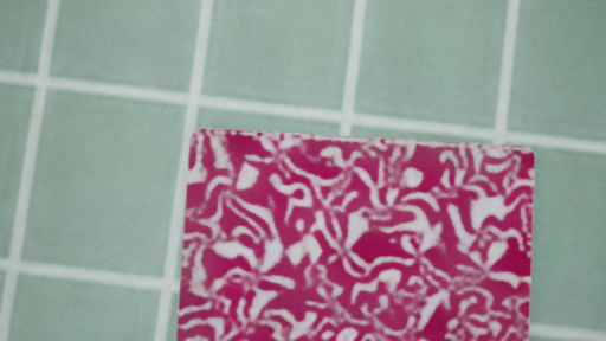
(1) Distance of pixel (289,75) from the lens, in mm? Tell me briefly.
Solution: From the lens, pixel (289,75) is about 560 mm away.
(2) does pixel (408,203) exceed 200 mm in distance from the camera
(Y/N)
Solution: Y.
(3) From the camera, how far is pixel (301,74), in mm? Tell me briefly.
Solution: The estimated depth of pixel (301,74) from the camera is 560 mm.
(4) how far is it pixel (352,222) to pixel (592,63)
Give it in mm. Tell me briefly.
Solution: The distance separating pixel (352,222) and pixel (592,63) is roughly 74 mm.
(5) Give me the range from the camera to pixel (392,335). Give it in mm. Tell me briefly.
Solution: The range from the camera to pixel (392,335) is 543 mm.
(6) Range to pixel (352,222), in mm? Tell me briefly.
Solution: The range from the camera to pixel (352,222) is 550 mm.
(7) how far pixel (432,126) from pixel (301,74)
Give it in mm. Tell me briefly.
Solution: Measured in 3D, the distance from pixel (432,126) to pixel (301,74) is 36 mm.
